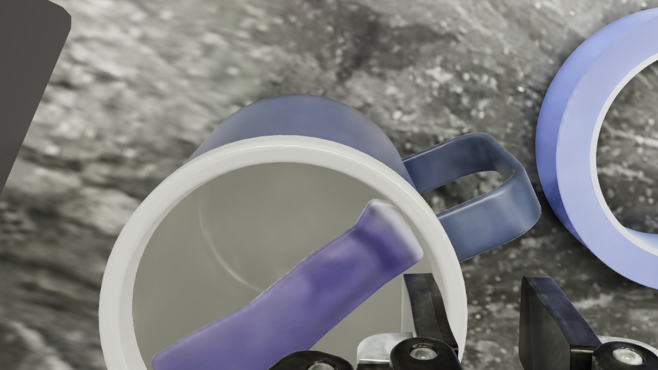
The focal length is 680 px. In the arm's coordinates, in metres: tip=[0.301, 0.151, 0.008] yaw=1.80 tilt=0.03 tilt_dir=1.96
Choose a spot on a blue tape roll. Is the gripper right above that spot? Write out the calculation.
Blue tape roll: at (574, 149)
Spot straight below the gripper: (416, 196)
Error right in the picture ≈ 0.052 m
Error up in the picture ≈ 0.025 m
Picture right, in the arm's axes = (cos(yaw), sin(yaw)) = (cos(1.80), sin(1.80)) = (-0.227, 0.974)
Picture up, in the arm's axes = (-sin(yaw), cos(yaw)) = (-0.974, -0.227)
Move = error right × picture right + error up × picture up = 0.052 × (-0.227, 0.974) + 0.025 × (-0.974, -0.227) = (-0.036, 0.045) m
Goal = tip + move = (0.301, 0.151) + (-0.036, 0.045) = (0.265, 0.196) m
Length of the move = √((-0.036)² + 0.045²) = 0.058 m
Lined up (within 0.02 m)? 0.058 ≥ 0.02, so no
